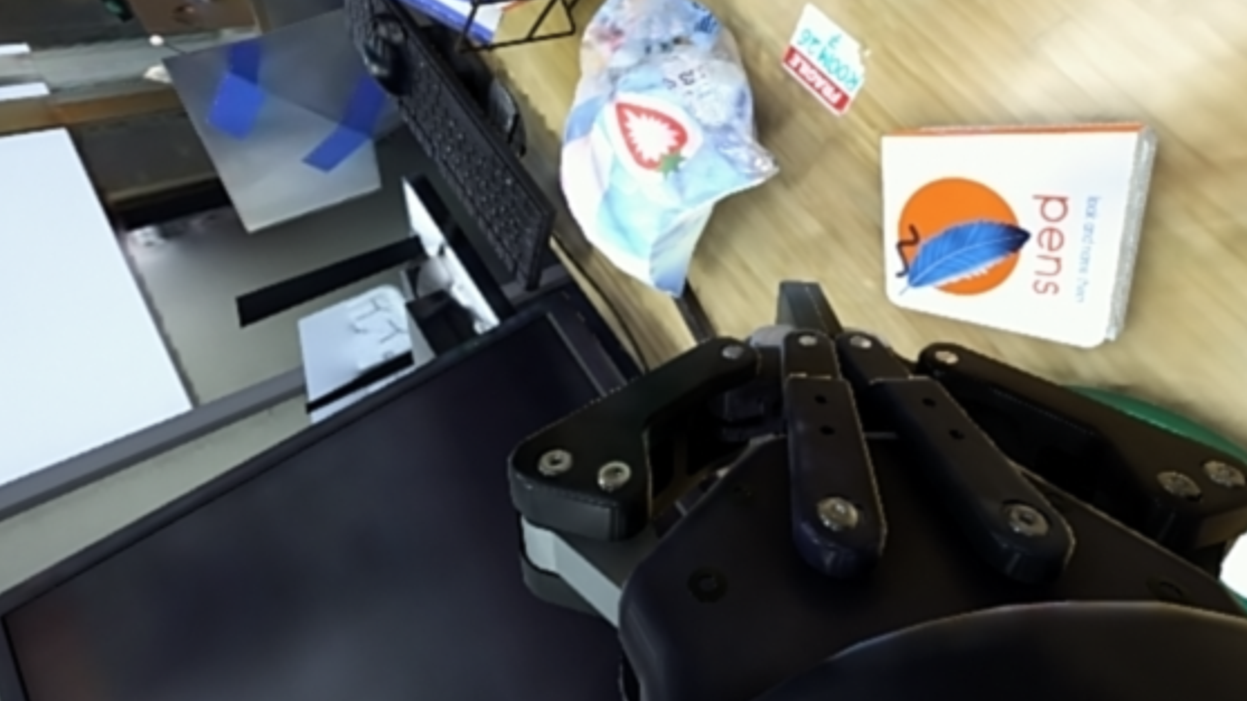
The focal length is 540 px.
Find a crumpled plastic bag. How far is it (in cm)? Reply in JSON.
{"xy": [643, 146], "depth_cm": 29.2}
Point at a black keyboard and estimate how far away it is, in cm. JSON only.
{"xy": [524, 238], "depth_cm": 52.7}
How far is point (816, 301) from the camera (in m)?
0.153
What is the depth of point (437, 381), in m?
0.466
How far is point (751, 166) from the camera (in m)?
0.281
